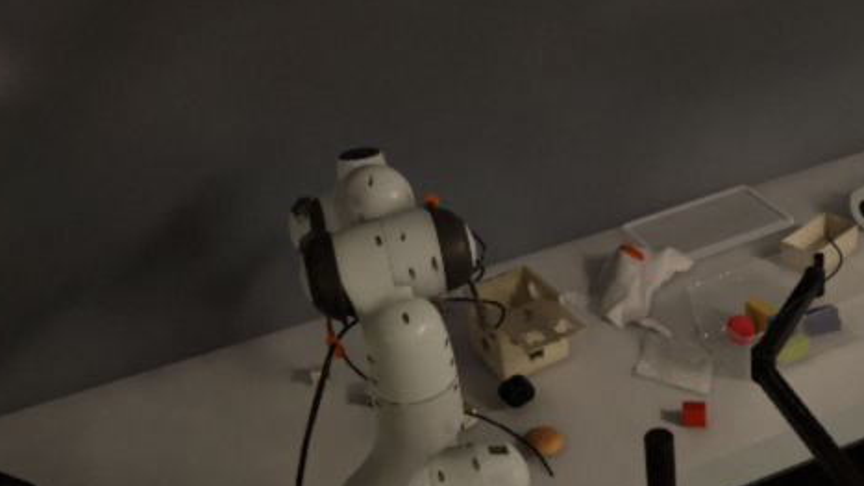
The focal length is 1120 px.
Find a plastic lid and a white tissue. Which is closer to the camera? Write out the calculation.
Plastic lid: pixel (726, 217), depth ≈ 253.3 cm
White tissue: pixel (678, 355), depth ≈ 211.9 cm
Depths: 211.9 < 253.3
Closer: white tissue
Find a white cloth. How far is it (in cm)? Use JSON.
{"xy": [611, 291], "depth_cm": 227.1}
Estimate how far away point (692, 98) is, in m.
2.476
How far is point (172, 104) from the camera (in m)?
2.031
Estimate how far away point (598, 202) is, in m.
2.499
